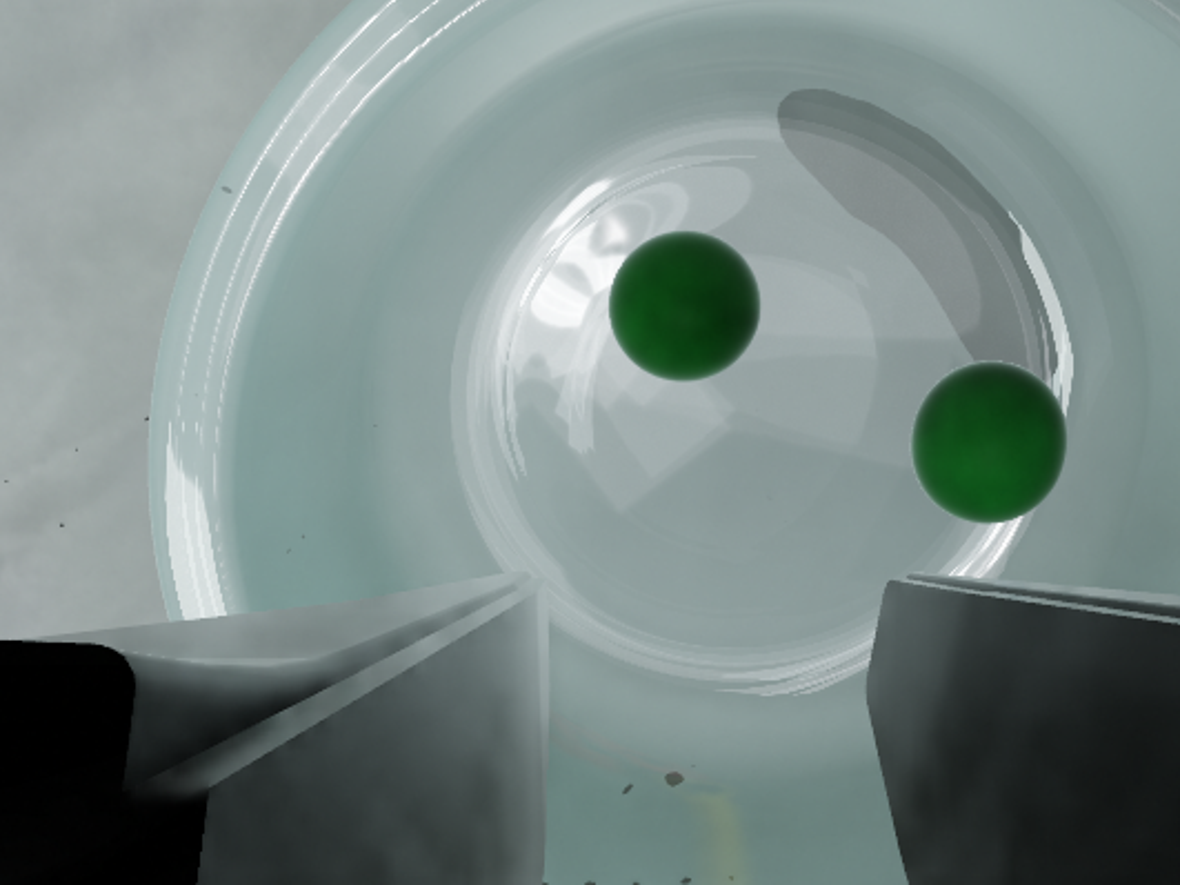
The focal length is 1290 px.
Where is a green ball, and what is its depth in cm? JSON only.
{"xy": [963, 459], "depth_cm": 13.0}
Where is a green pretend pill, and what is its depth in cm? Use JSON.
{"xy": [712, 296], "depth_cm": 12.6}
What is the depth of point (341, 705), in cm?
2.4
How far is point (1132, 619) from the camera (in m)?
0.050
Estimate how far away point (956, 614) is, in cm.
7.1
